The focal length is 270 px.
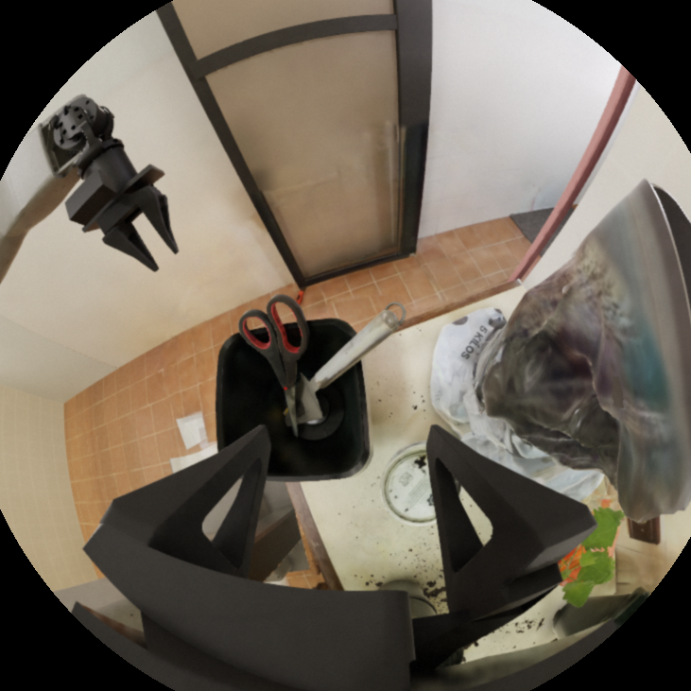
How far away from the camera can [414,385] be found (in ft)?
1.315

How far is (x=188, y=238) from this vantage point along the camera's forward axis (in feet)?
3.290

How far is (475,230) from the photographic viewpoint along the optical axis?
5.109 ft

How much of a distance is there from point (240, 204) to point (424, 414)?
1070 mm

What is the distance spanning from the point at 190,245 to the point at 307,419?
3.659 feet

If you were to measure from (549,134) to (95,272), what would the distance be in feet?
8.342

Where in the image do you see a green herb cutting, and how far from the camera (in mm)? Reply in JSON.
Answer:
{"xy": [601, 515], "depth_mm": 137}

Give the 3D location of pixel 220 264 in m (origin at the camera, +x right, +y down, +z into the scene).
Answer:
(-0.642, -0.416, 1.232)

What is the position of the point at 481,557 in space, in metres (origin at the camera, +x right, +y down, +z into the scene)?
(0.038, 0.059, 0.051)

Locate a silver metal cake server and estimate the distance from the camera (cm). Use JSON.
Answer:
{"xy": [302, 405], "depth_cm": 35.0}

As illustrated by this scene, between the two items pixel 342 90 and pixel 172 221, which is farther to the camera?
pixel 172 221

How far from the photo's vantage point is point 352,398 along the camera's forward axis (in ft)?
1.016

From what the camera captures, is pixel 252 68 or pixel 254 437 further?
pixel 252 68

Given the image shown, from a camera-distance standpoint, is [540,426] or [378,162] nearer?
[540,426]

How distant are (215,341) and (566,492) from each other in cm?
172.6

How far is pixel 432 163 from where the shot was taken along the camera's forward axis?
1.037 meters

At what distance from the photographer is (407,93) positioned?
0.605 m

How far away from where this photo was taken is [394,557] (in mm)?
316

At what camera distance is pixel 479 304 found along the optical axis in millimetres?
427
